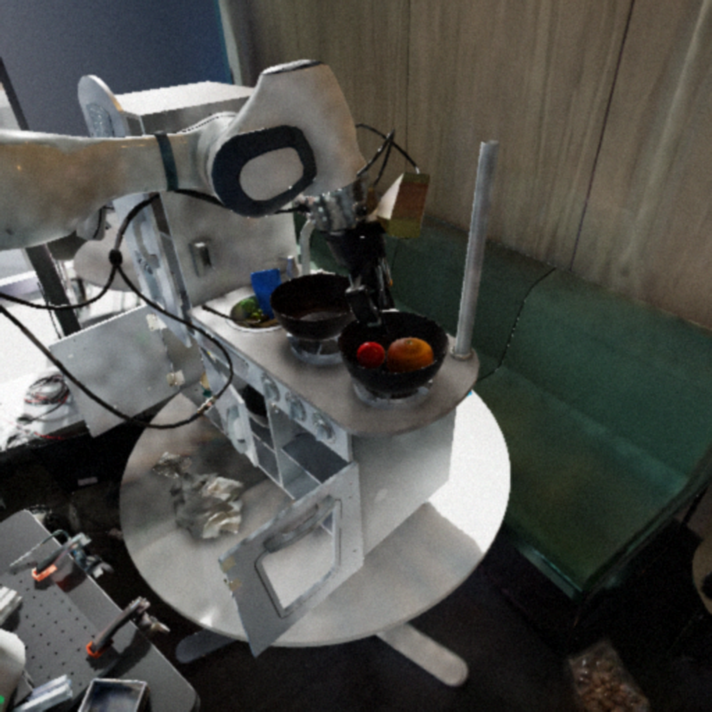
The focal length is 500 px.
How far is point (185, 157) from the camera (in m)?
0.596
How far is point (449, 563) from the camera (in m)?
1.049
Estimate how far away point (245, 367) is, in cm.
95.7
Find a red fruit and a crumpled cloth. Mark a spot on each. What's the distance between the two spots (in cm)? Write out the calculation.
Red fruit: pixel (373, 359), depth ~ 79.3 cm
Crumpled cloth: pixel (189, 495), depth ~ 114.3 cm
Offset in the image plane ~ 51.6 cm
Depth offset = 114.3 - 79.3 = 35.0 cm
Straight-line distance = sqrt(offset in the image plane**2 + depth offset**2) = sqrt(51.6**2 + 35.0**2) = 62.4 cm
